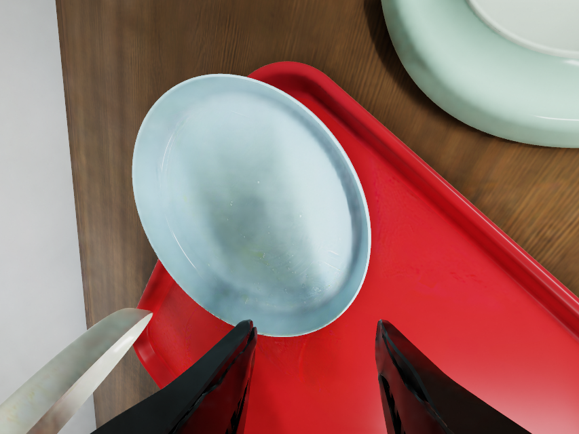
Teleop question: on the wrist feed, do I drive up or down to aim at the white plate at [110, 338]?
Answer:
down
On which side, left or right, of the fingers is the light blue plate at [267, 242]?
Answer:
left
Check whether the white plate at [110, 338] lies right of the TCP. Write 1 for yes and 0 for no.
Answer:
0
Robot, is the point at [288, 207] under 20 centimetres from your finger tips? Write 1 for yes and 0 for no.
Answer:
1
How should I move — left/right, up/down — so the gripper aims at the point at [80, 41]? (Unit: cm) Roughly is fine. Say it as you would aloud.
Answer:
left by twenty-four centimetres, up by thirteen centimetres
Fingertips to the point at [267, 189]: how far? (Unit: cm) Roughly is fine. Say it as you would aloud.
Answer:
eleven centimetres
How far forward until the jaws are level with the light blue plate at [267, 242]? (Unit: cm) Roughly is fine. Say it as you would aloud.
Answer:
eleven centimetres
